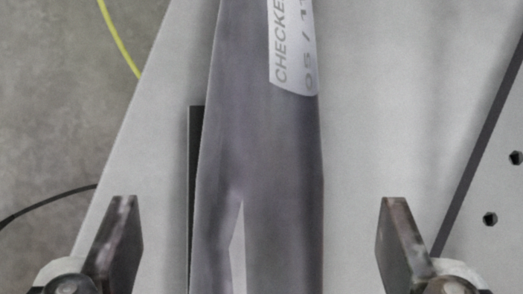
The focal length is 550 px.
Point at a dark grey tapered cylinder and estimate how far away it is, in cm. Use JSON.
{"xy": [242, 199], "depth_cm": 17.8}
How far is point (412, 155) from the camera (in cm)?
22.2
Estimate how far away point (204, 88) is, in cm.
22.0
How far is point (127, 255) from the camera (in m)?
0.152
